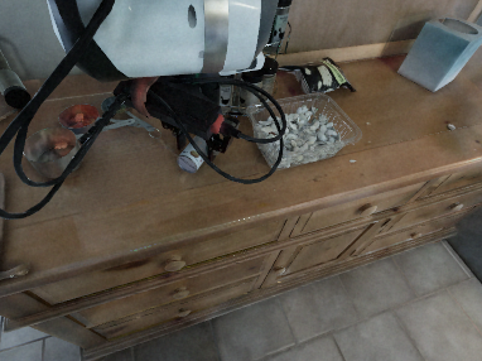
Would a 7.6 cm slot accommodate the blue-grey container located at (448, 33) widthwise?

no

